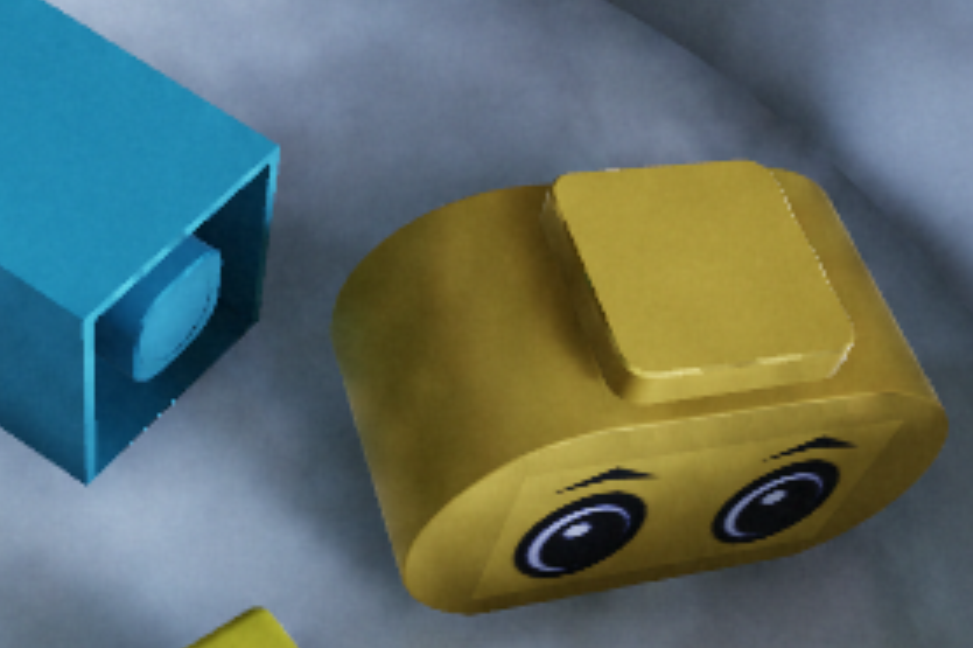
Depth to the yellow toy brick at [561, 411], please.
The yellow toy brick at [561, 411] sits about 15.7 centimetres away.
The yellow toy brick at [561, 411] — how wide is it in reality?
Something like 6.0 centimetres.
